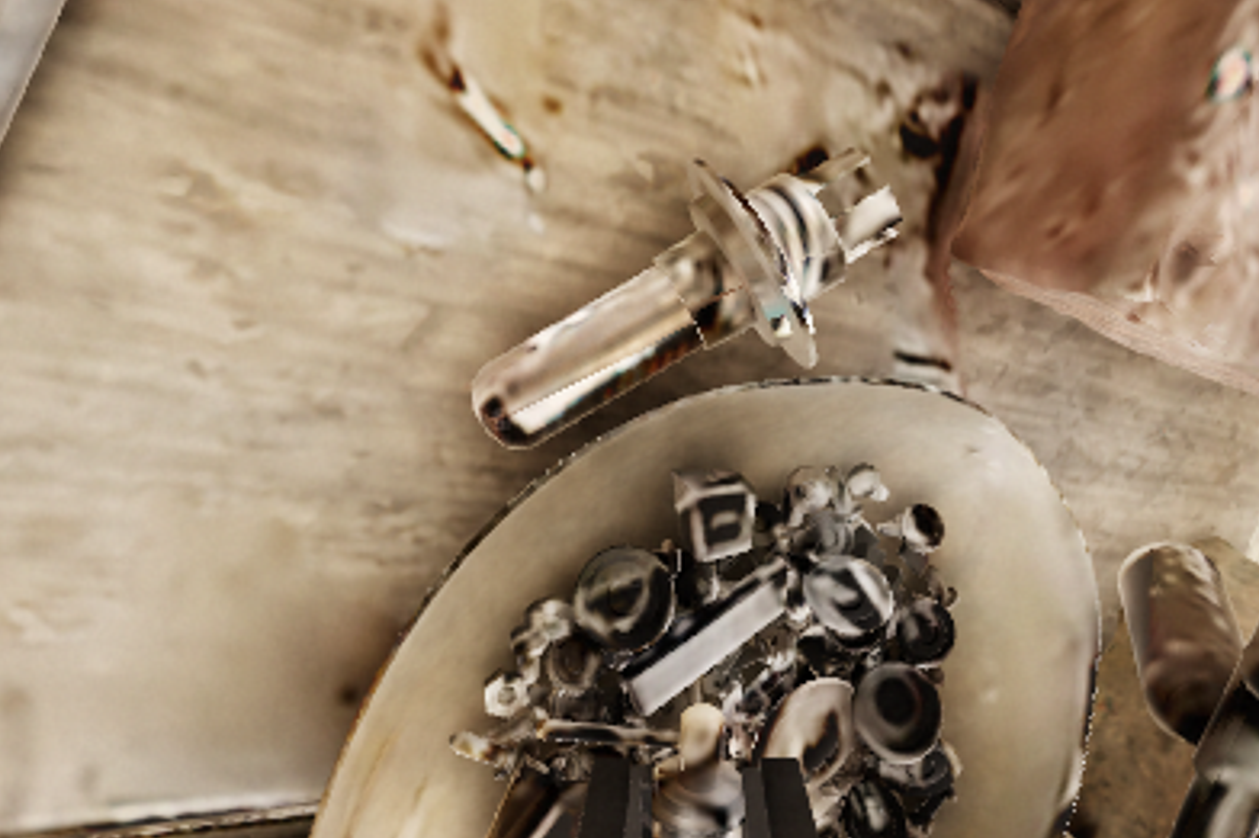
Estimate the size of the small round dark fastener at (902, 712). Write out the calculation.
Real size ≈ 2.2 cm
Edge pixels: (851, 712), (941, 712)
Apparent size = 941 − 851 = 90 px
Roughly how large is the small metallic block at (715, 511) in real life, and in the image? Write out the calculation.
Real size ≈ 1.6 cm
Edge pixels: (677, 516), (754, 507)
Apparent size = √((754 − 677)² + (516 − 507)²) = 78 px
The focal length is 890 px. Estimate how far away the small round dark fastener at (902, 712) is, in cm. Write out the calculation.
Depth = focal length × real size / apparent size = 890 × 2.2 / 90 = 21.8 cm
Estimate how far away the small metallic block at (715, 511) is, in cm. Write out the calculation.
Depth = focal length × real size / apparent size = 890 × 1.6 / 78 = 18.3 cm
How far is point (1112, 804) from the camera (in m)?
0.26
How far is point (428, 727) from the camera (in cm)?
16.3
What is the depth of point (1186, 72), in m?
0.15
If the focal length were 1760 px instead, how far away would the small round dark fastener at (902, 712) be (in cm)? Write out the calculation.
Depth = focal length × real size / apparent size = 1760 × 2.2 / 90 = 43.0 cm
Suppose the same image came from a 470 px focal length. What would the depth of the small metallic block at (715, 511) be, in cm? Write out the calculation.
Depth = focal length × real size / apparent size = 470 × 1.6 / 78 = 9.6 cm
